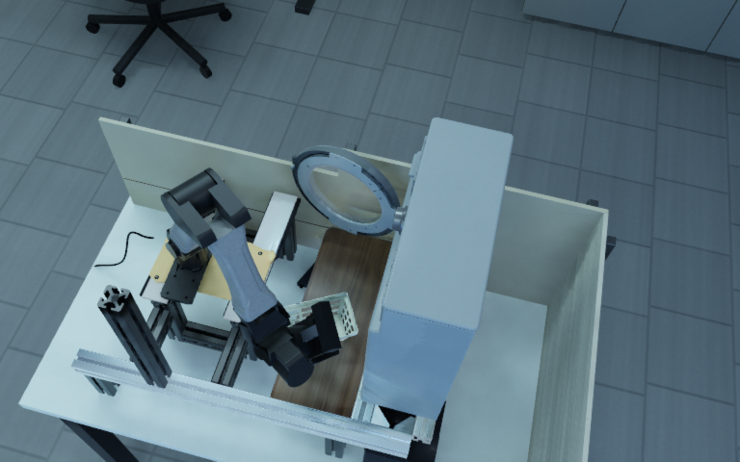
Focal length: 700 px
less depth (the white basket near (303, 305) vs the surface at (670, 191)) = the white basket near (303, 305)
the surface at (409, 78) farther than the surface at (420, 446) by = 1.7 m
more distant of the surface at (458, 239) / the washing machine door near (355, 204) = the washing machine door near (355, 204)
